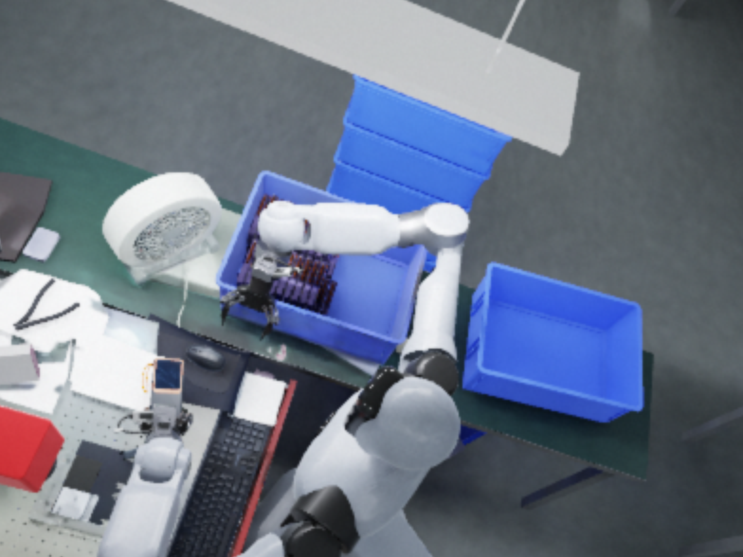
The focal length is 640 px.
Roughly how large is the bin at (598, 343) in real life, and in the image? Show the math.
Real size ≈ 50.9 cm
Edges: (470, 323), (642, 365)
Apparent size = √((642 − 470)² + (365 − 323)²) = 177 px
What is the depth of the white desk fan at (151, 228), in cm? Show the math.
Real size ≈ 27.9 cm
Edges: (111, 246), (217, 199)
Apparent size = √((217 − 111)² + (246 − 199)²) = 116 px
Depth = focal length × real size / apparent size = 640 × 27.9 / 116 = 153.9 cm
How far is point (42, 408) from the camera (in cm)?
148.6
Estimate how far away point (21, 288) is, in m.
1.56
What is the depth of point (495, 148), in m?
2.04
